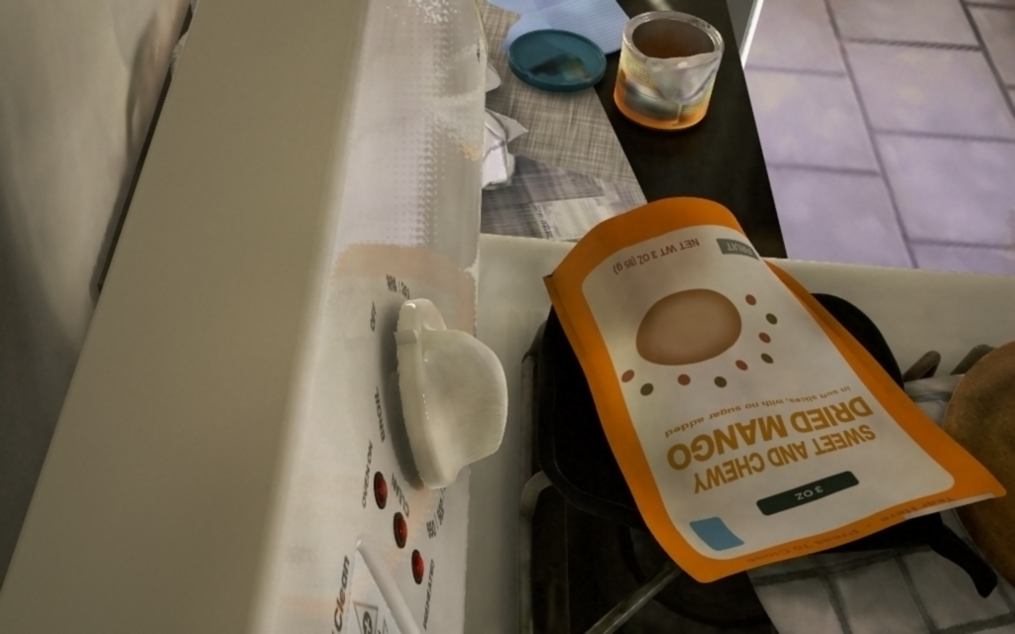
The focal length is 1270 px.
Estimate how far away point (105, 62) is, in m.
0.908
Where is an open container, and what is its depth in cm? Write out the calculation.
Location: (671, 91)
Opposite edges: (662, 130), (679, 12)
Size in pixels = sqrt((679 - 662)^2 + (130 - 12)^2) = 119 px
True size ≈ 10.5 cm
Distance from the camera = focal length * true size / size in pixels = 1270 * 10.5 / 119 = 112.1 cm
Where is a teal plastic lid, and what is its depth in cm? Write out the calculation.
Location: (578, 60)
Opposite edges: (508, 54), (605, 66)
Size in pixels = sqrt((605 - 508)^2 + (66 - 54)^2) = 98 px
True size ≈ 8.6 cm
Distance from the camera = focal length * true size / size in pixels = 1270 * 8.6 / 98 = 111.4 cm
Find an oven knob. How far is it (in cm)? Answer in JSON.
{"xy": [444, 370], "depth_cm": 33.7}
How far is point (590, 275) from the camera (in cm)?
58.4
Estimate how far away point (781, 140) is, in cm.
231.3
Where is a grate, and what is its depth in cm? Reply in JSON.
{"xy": [524, 580], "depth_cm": 55.5}
